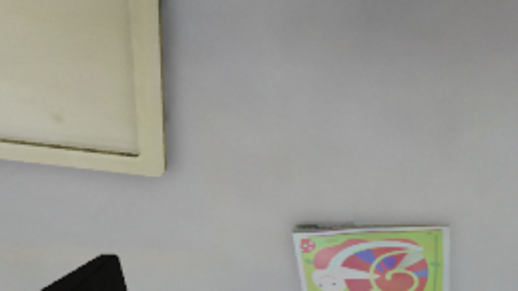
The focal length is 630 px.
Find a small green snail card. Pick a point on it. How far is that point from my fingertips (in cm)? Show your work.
Where the fingertips would meet: pixel (367, 277), depth ≈ 11.6 cm
Small green snail card: pixel (412, 259), depth ≈ 28.7 cm
Forward = object depth - fingertip depth = 28.7 - 11.6 = 17.1 cm
Right of the fingertips ≈ 2.8 cm
Down from the fingertips ≈ 3.3 cm
Straight-line distance = √(forward² + right² + down²) = √(17.1² + 2.8² + 3.3²) = 17.6 cm
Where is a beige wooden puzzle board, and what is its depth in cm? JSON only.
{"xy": [81, 63], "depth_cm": 24.5}
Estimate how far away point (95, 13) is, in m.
0.234
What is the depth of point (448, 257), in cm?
28.5
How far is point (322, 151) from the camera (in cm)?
26.2
